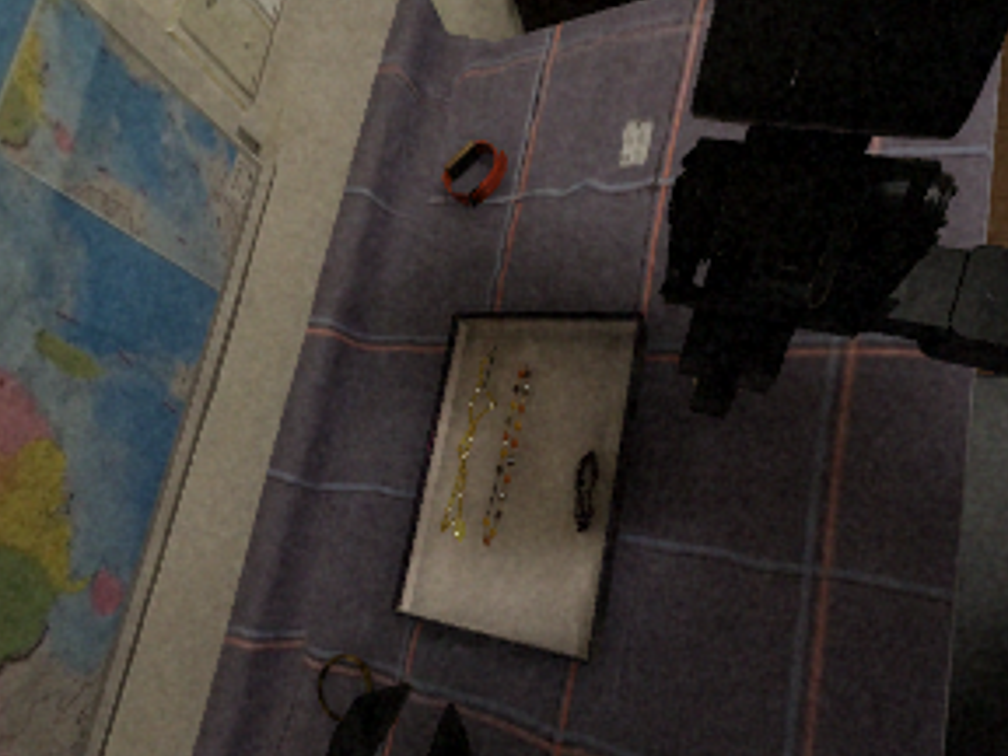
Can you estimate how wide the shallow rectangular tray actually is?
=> Something like 20.0 cm.
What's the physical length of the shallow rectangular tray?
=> close to 31.9 cm
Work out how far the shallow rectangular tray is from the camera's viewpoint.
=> It's about 53.9 cm away.
